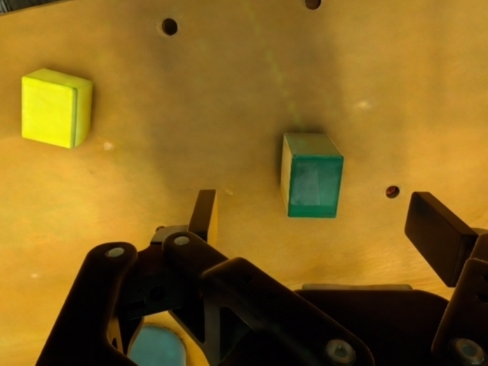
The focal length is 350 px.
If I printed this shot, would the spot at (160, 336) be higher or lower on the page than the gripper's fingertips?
Lower
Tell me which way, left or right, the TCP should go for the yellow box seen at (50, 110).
Left
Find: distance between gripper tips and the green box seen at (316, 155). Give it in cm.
2.6 cm
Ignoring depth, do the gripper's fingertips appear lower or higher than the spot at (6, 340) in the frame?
Higher
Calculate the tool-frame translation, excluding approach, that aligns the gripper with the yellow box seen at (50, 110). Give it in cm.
13.1 cm to the left / 3.5 cm up
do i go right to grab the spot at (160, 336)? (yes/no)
No
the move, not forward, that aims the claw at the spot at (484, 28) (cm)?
10.8 cm to the right / 7.5 cm up
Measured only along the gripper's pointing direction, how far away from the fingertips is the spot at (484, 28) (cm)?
6.1 cm
